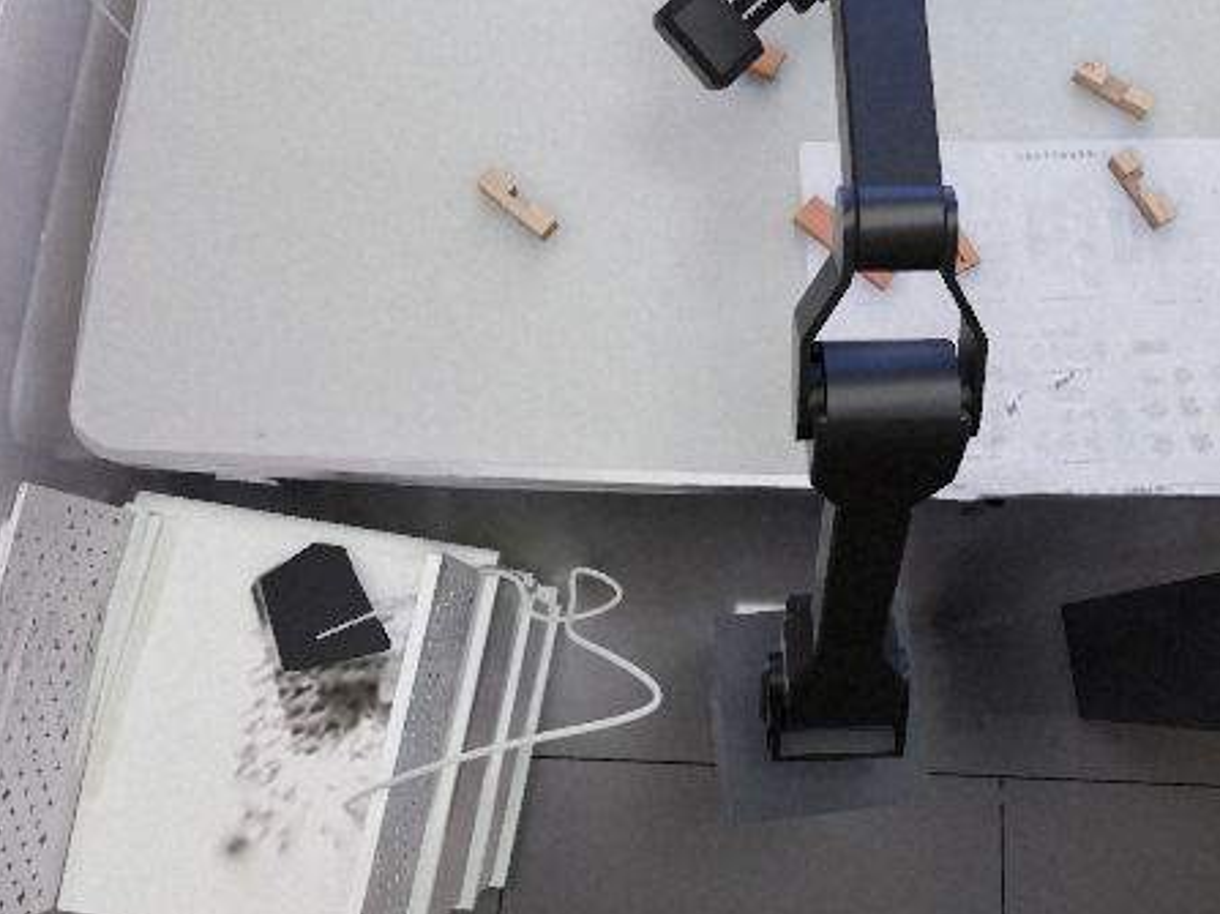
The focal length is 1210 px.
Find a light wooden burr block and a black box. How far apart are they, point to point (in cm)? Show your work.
Light wooden burr block: at (1134, 99), depth ≈ 97.9 cm
Black box: at (287, 590), depth ≈ 105.9 cm
Difference in the image plane ≈ 82.8 cm
Depth difference = 105.9 - 97.9 = 8.0 cm
Distance = √(difference in the image plane² + depth difference²) = √(82.8² + 8.0²) = 83.2 cm
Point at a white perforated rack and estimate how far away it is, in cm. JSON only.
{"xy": [200, 768], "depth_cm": 102.7}
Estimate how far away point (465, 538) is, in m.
1.55
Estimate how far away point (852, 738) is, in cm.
75.6
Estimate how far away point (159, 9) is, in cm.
97.6
